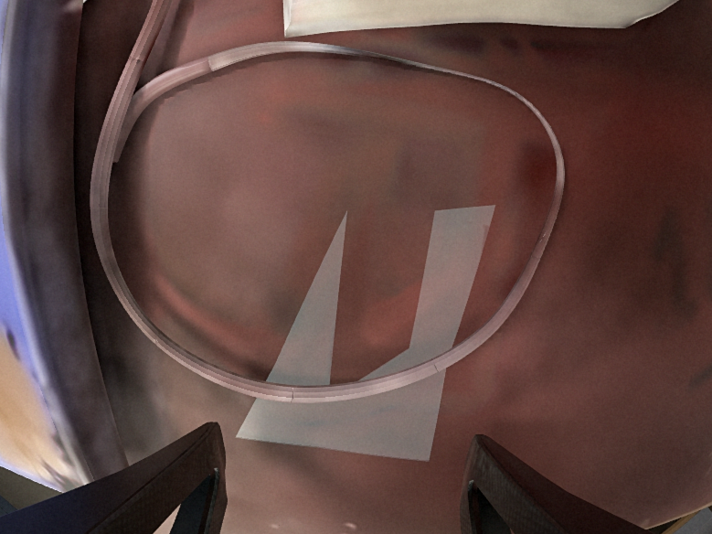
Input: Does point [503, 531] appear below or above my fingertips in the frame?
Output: below
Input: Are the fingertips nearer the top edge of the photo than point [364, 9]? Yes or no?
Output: no
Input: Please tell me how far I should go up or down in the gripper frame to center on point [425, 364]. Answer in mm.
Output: up 21 millimetres
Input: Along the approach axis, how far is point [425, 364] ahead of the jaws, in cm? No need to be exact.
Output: 1 centimetre
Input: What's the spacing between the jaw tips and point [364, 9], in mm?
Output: 104 millimetres
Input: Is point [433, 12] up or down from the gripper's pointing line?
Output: up
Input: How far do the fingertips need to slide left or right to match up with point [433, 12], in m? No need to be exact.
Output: right 0.02 metres
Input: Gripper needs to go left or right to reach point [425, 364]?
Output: right
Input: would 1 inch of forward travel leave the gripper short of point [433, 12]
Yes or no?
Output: no
